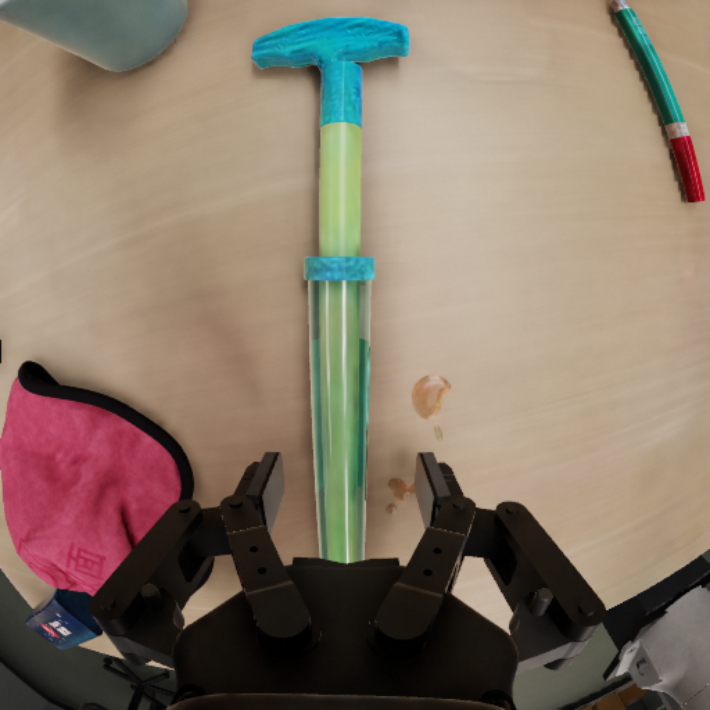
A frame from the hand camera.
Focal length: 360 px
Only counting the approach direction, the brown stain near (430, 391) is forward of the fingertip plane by 3 cm.
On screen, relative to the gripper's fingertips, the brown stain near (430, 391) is higher.
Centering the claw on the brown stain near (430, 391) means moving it 4 cm to the right and 3 cm up.
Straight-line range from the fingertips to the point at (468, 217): 13 cm.
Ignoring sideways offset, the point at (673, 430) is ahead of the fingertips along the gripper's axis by 4 cm.
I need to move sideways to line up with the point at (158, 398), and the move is 11 cm to the left.
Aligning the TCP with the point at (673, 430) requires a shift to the right.
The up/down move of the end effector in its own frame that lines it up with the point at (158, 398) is 2 cm up.
